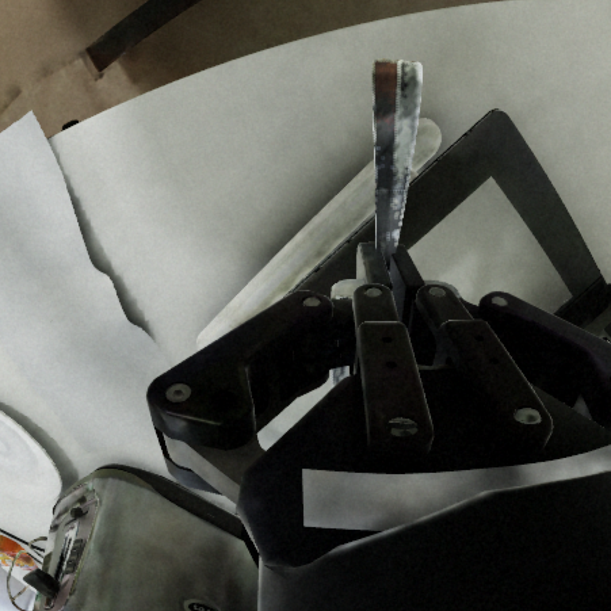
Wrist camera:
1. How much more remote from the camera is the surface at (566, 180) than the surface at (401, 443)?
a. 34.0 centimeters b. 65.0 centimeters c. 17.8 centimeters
c
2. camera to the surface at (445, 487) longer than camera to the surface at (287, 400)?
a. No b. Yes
a
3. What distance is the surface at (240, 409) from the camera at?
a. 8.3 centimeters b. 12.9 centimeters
a
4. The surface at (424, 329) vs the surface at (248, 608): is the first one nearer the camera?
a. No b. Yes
b
